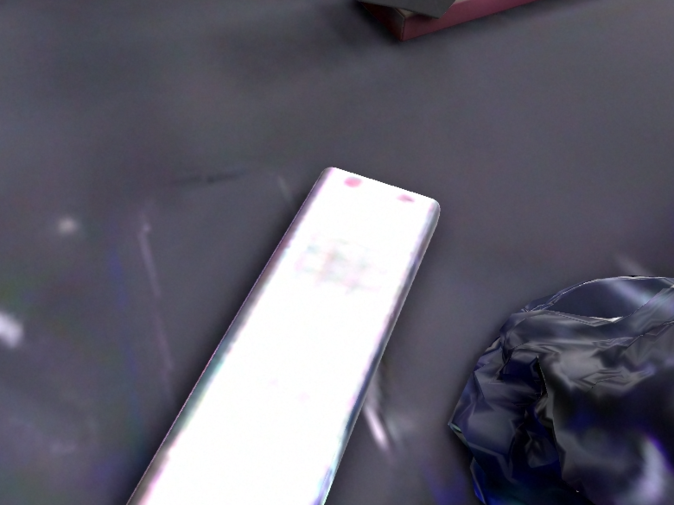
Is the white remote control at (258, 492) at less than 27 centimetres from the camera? Yes.
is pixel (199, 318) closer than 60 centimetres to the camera Yes.
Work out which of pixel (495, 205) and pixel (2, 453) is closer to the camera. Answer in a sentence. The closer one is pixel (2, 453).
